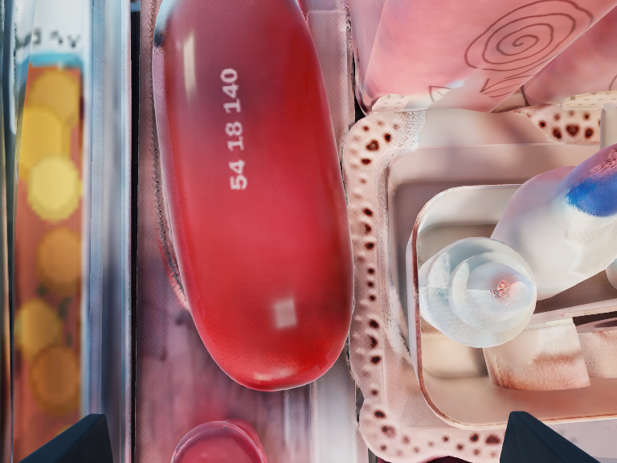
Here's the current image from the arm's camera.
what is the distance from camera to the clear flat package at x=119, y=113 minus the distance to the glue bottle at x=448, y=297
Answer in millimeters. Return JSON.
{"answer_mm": 40}
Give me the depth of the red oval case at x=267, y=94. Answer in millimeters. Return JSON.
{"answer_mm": 210}
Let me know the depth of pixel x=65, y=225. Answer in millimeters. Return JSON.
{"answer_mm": 198}
